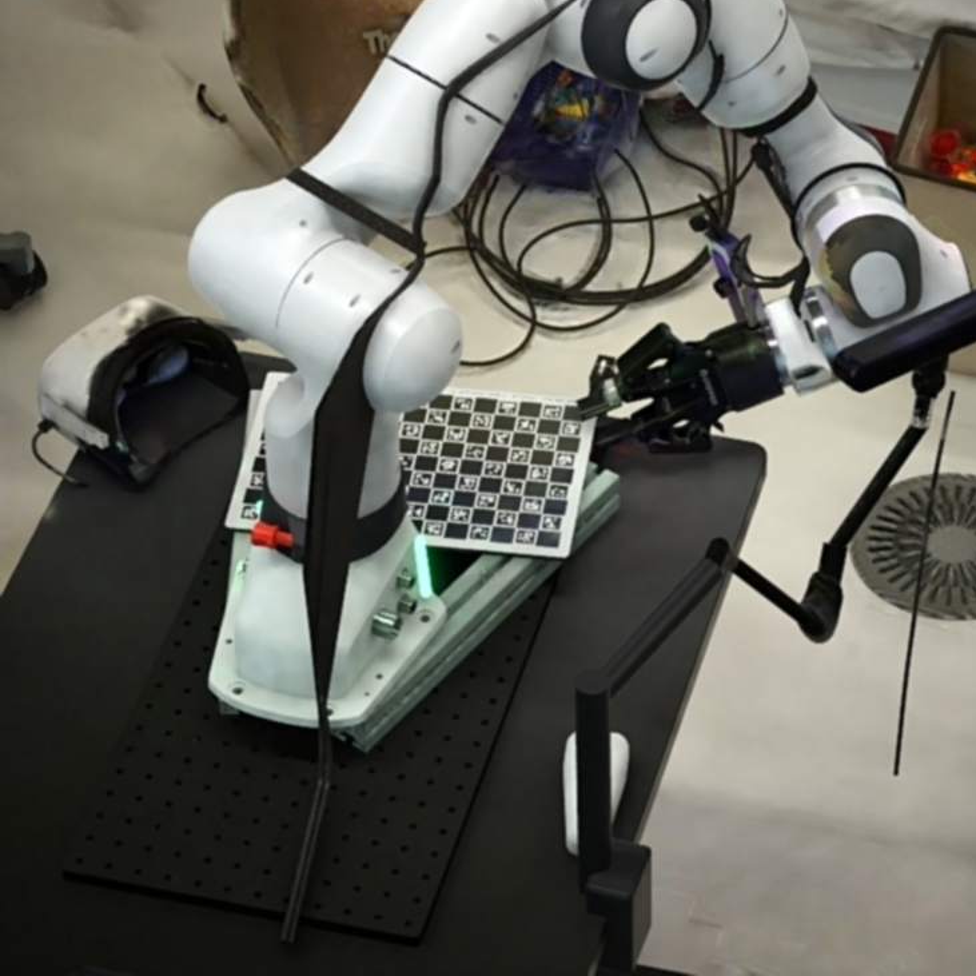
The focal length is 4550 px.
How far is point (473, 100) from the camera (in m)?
3.590
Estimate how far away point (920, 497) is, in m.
5.100
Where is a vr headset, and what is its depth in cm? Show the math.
Pixel: (135, 385)
Edge pixels: (102, 315), (193, 437)
Span in the image = sqrt((193 - 102)**2 + (437 - 315)**2) = 152 px
Physical span ~ 13.6 cm
Distance = focal length * physical span / span in the image = 4550 * 13.6 / 152 = 407.1 cm
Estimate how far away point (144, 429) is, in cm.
408.5
